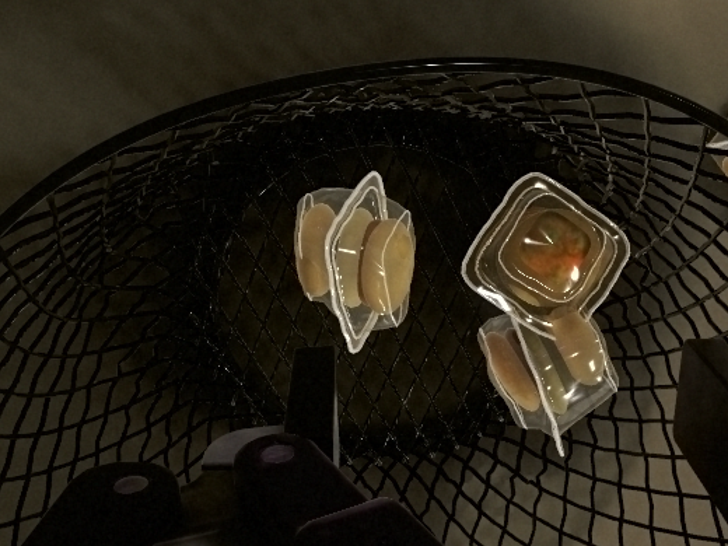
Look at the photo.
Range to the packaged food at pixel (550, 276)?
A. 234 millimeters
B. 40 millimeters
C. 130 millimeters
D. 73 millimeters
A

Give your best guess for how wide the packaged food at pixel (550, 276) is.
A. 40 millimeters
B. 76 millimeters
A

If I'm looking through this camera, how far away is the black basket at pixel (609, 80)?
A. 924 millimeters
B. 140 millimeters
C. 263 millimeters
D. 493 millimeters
B

